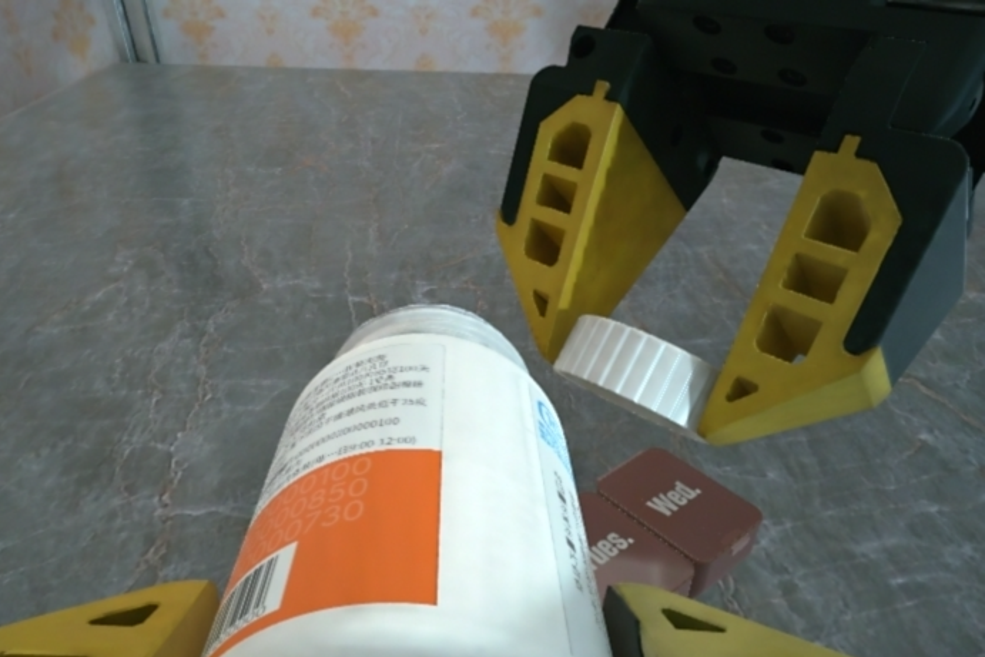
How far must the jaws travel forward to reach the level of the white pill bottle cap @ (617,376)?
82 millimetres.

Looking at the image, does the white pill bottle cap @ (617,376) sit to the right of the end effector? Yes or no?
Yes.

